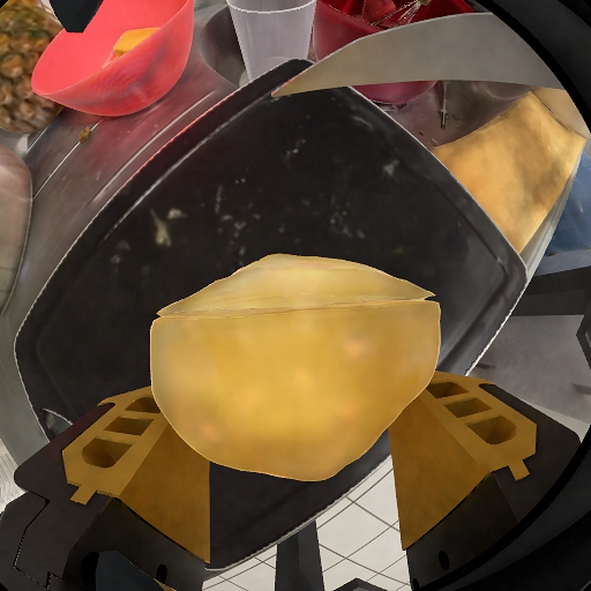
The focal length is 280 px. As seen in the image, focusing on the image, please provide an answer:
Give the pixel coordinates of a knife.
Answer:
(433,50)

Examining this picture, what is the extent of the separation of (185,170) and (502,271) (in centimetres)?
21.5

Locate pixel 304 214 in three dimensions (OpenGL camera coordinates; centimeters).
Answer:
(0.5, 4.5, -15.3)

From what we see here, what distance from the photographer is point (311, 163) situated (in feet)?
0.509

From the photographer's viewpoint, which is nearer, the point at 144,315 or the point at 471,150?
the point at 144,315

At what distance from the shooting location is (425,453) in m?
0.058

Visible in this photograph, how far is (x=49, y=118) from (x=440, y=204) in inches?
13.67

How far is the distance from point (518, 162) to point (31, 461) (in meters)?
0.323

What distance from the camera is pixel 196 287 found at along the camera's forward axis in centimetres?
14.9

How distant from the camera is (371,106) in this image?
16.1cm

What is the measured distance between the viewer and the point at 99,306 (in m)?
0.147

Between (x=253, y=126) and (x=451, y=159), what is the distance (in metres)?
0.143

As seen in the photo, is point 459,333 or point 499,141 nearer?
point 459,333

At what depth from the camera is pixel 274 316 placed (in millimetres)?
51

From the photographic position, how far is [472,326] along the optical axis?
152 mm

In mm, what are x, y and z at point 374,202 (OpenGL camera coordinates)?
(46, 54, -154)

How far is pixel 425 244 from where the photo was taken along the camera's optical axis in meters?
0.153

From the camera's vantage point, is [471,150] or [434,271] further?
[471,150]
